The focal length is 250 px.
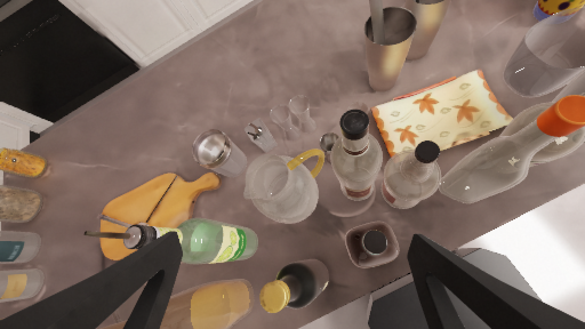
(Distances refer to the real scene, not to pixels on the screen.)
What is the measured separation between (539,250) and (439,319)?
1.54 m

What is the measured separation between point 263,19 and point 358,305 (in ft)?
4.33

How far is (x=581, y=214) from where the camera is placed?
1139mm

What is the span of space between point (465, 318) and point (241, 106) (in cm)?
111.6

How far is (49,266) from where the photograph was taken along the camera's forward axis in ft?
2.30

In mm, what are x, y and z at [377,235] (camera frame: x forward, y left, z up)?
(314, -107, -90)

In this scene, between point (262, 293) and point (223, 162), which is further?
point (223, 162)

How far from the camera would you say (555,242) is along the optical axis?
44.45 inches

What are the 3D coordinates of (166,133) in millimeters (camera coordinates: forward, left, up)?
(750, 380, 95)

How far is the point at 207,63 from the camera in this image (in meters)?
0.80

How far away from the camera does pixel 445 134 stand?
53.3cm

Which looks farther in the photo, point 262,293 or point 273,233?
point 273,233

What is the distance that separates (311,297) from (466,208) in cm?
36.0

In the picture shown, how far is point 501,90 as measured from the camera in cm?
54.5

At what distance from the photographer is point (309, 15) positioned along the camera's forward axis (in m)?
0.76

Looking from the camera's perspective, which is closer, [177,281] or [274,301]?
[274,301]

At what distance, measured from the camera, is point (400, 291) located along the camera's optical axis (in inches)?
40.09
